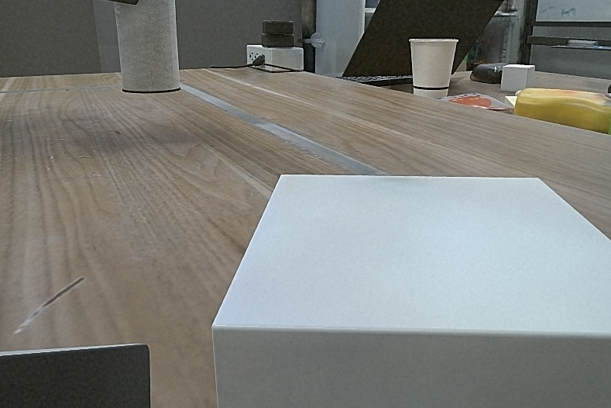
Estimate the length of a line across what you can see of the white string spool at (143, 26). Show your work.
Actual span ≈ 4.6 cm
Endpoints: (117, 28), (175, 25)
Span in the image = √((175 − 117)² + (28 − 25)²) = 58 px
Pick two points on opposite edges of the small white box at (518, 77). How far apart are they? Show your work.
Actual span ≈ 6.7 cm
Endpoints: (501, 76), (533, 79)
Span in the image = √((533 − 501)² + (79 − 76)²) = 32 px
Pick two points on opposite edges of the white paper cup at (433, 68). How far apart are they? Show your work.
Actual span ≈ 7.2 cm
Endpoints: (411, 68), (452, 68)
Span in the image = 452 − 411 = 41 px
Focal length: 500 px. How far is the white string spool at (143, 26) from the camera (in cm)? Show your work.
Depth = focal length × actual span / span in the image = 500 × 4.6 / 58 = 39.7 cm
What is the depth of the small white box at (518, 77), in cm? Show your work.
Depth = focal length × actual span / span in the image = 500 × 6.7 / 32 = 104.7 cm
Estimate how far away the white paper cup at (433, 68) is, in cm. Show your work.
Depth = focal length × actual span / span in the image = 500 × 7.2 / 41 = 87.8 cm
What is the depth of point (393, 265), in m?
0.080
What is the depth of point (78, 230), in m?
0.253
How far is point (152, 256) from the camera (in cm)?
22.6
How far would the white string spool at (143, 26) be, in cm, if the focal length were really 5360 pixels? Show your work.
Depth = focal length × actual span / span in the image = 5360 × 4.6 / 58 = 425.1 cm
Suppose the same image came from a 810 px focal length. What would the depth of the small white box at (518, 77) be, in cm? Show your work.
Depth = focal length × actual span / span in the image = 810 × 6.7 / 32 = 169.6 cm
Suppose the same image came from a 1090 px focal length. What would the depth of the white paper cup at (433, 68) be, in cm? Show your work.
Depth = focal length × actual span / span in the image = 1090 × 7.2 / 41 = 191.4 cm
